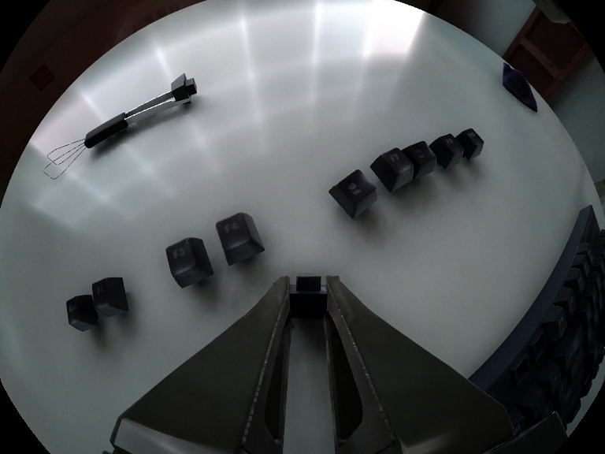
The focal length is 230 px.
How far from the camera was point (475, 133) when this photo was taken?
11.4cm

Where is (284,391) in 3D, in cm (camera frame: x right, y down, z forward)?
(-0.6, 5.3, 6.2)

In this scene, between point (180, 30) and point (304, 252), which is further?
point (180, 30)

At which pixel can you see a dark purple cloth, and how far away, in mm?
(525, 91), 158 mm

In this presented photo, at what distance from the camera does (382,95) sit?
0.140 metres

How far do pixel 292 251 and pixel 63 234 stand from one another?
0.529 feet

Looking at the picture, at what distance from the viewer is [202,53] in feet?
0.517

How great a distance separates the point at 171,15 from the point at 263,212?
0.377 meters

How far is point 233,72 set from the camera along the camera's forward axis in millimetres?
145

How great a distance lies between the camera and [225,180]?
115mm

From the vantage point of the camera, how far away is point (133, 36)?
19.3 centimetres

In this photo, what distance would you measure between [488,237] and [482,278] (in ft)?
0.085

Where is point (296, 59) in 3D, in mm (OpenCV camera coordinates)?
(-5, -132, 152)

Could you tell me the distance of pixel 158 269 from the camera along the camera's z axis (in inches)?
3.88

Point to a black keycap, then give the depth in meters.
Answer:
(547, 322), 0.068 meters

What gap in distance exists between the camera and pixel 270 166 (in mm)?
118

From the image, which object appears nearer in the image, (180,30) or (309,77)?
(309,77)

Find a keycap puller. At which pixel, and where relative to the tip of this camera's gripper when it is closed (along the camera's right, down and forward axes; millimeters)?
(118, 125), offset (-132, -96, 27)

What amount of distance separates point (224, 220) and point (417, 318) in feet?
0.317

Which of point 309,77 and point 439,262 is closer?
point 439,262
